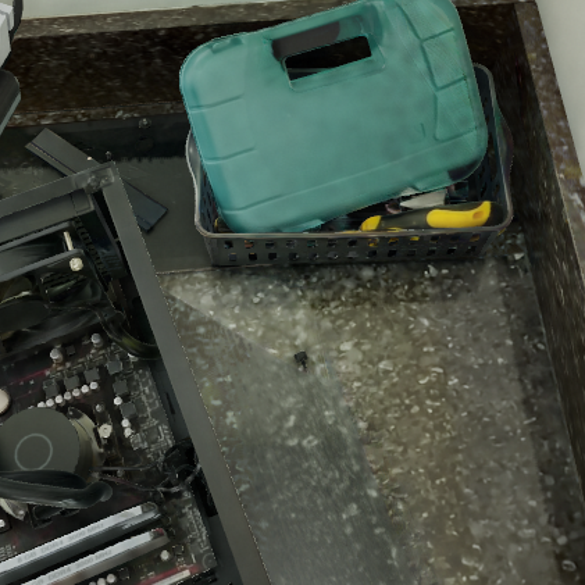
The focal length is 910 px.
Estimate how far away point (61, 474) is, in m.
0.568
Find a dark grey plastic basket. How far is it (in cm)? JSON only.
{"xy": [345, 253], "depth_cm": 77.9}
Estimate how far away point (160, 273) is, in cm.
79.9
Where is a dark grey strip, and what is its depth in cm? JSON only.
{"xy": [64, 164], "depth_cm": 84.6}
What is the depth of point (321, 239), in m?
0.742
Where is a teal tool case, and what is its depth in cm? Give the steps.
Pixel: (342, 134)
Opposite edges: (199, 154), (475, 74)
Size in pixels = sqrt((475 - 199)^2 + (154 - 74)^2) = 287 px
Actual size: about 23.8 cm
Distance from the camera = focal length * actual size / size in pixels = 910 * 23.8 / 287 = 75.5 cm
